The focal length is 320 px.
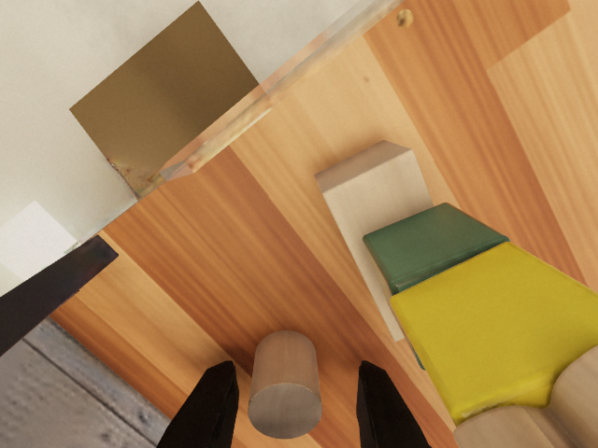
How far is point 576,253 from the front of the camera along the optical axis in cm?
13.7

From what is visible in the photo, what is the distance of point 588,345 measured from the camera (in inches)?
1.69

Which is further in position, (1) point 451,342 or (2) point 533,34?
(2) point 533,34

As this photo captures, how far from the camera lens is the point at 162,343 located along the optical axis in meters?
0.14

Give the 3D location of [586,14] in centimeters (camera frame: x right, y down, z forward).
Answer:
(9.6, -7.0, 10.8)

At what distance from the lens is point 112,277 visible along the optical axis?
133mm

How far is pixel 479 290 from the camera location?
0.197ft

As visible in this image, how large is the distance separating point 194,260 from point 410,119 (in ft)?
0.33

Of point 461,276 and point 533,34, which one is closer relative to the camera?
point 461,276

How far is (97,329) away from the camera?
5.57 inches

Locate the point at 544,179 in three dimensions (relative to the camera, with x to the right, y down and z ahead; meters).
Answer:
(0.096, -0.017, 0.126)

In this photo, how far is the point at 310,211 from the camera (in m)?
0.13

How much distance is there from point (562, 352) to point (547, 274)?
0.02 metres

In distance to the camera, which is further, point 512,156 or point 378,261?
point 512,156

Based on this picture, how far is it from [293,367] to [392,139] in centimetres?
9.4

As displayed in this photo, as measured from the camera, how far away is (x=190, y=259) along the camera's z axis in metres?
0.13

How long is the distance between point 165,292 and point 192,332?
0.02m

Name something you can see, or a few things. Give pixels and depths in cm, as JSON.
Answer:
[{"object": "yellow block", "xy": [489, 330], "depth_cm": 5.2}, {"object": "green block", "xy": [406, 259], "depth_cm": 7.7}, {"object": "wooden cylinder", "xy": [296, 385], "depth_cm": 11.7}]
